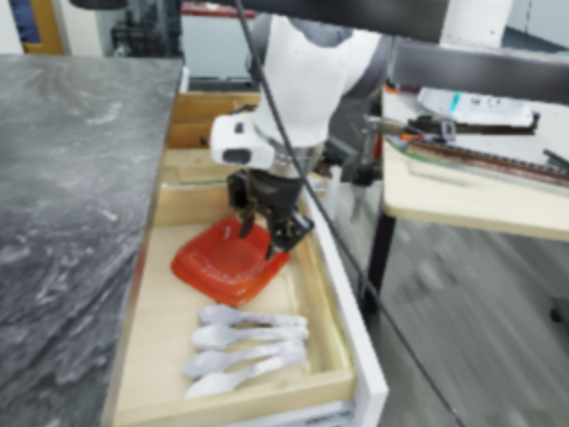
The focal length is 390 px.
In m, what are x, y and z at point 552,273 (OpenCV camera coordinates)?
(1.198, 0.261, 1.647)

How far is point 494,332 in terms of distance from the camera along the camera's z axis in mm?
1415

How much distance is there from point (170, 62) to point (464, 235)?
152.2cm

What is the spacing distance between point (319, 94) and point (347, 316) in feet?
0.86

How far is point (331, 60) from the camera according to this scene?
345 millimetres

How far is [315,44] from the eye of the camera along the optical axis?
337mm

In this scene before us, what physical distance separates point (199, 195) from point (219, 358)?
283 mm

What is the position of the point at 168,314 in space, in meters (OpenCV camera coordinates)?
(-0.158, 0.135, 0.595)

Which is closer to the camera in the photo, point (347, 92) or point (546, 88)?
point (546, 88)

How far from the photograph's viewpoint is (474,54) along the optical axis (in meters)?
0.20

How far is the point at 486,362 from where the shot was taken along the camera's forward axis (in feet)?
4.35

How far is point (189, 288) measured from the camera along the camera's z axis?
63.0cm

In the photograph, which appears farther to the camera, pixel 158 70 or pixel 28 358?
pixel 158 70

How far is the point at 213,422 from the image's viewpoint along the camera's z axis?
17.21 inches

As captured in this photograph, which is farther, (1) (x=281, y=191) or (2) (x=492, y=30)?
(2) (x=492, y=30)

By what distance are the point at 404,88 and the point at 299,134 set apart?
0.56 meters

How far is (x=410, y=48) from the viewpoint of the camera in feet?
0.66

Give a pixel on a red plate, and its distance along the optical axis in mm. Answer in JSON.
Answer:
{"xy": [245, 296], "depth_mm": 609}
